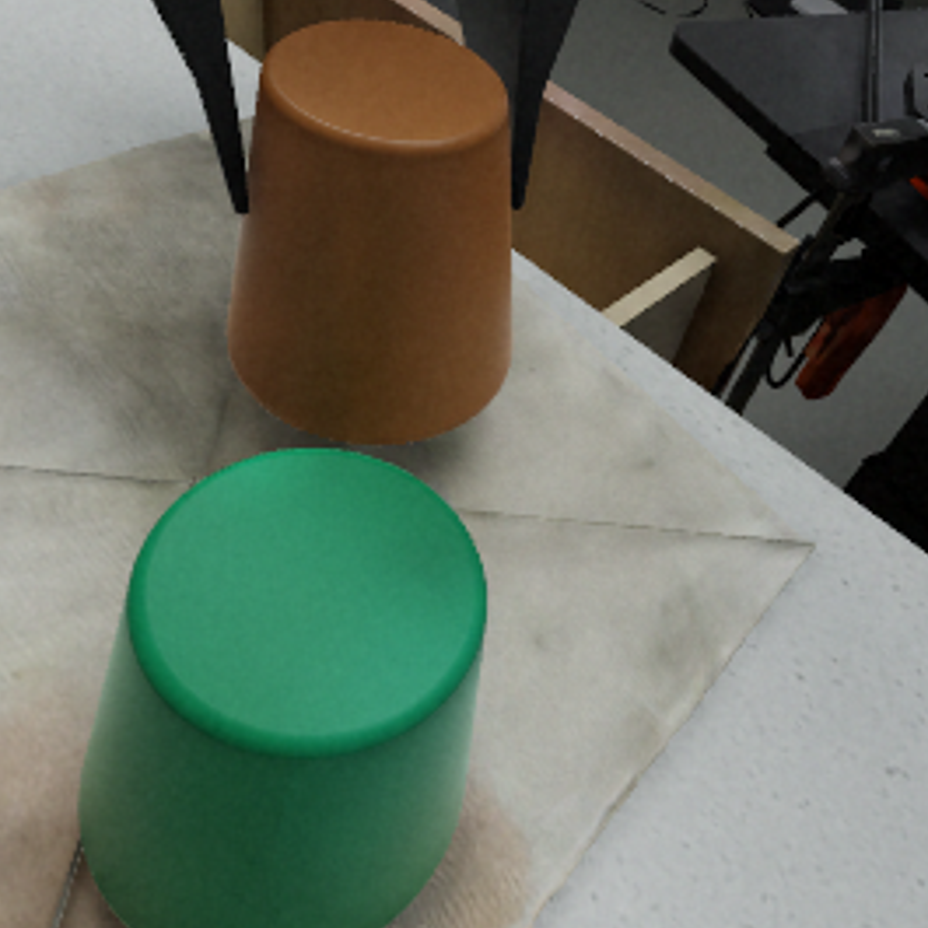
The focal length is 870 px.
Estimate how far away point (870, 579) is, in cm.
26.8
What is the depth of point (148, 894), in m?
0.15
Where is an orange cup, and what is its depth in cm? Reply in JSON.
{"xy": [334, 250], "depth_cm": 18.7}
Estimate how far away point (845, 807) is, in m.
0.22
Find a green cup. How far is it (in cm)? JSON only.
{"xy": [292, 684], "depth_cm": 12.1}
